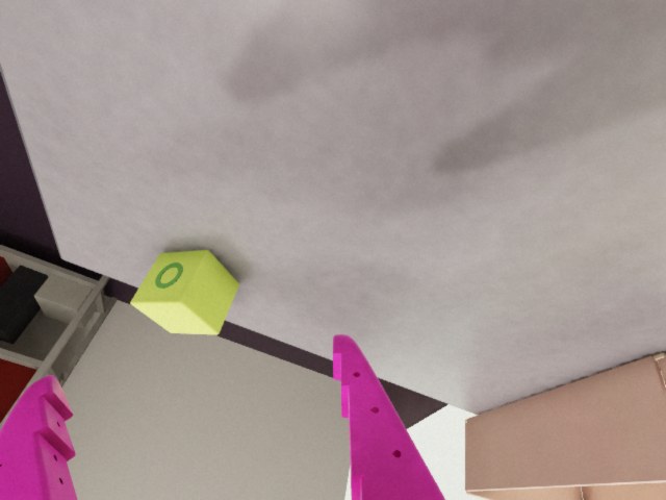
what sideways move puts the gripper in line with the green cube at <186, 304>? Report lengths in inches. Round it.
Left by 2 in.
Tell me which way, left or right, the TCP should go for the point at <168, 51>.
Left.
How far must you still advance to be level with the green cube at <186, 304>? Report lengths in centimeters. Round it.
About 5 cm.
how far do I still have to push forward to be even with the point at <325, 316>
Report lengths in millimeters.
About 74 mm.
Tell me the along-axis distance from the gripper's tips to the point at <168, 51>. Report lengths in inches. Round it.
About 2 in.
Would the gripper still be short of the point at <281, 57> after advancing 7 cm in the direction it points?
No.
